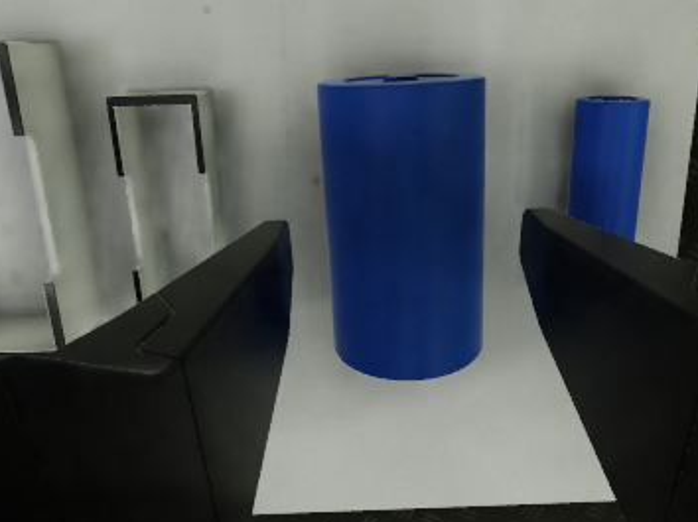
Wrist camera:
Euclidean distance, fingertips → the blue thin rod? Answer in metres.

0.051 m

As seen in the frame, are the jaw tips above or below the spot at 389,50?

below

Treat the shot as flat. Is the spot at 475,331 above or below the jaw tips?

below

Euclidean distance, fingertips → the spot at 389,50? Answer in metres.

0.047 m

